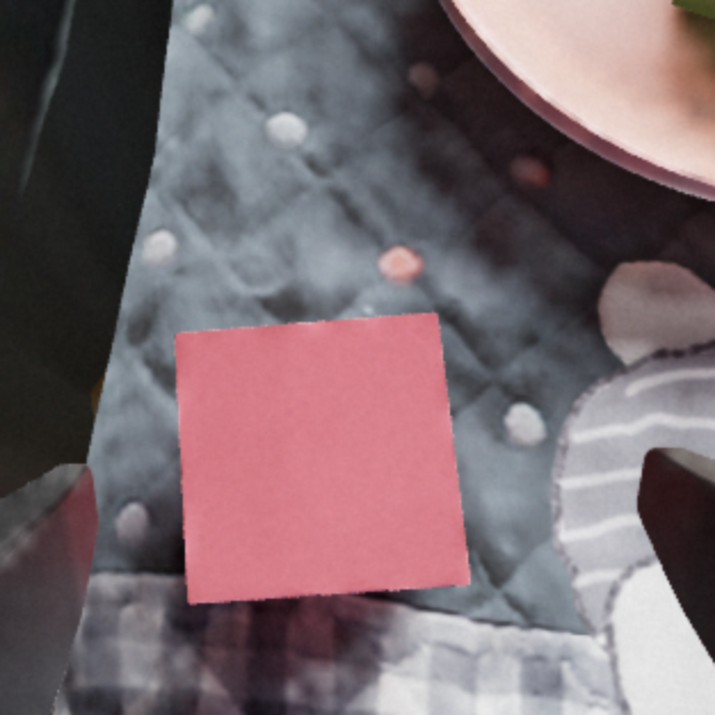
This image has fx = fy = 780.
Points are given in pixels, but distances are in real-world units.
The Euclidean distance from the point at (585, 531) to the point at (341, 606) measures 6.0 centimetres.
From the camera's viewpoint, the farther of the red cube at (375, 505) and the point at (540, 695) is the point at (540, 695).
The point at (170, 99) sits 21.2 centimetres from the camera.
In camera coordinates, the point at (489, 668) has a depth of 18.1 centimetres.
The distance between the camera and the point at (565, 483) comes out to 19.4 centimetres.
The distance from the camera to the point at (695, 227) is 21.5 centimetres.
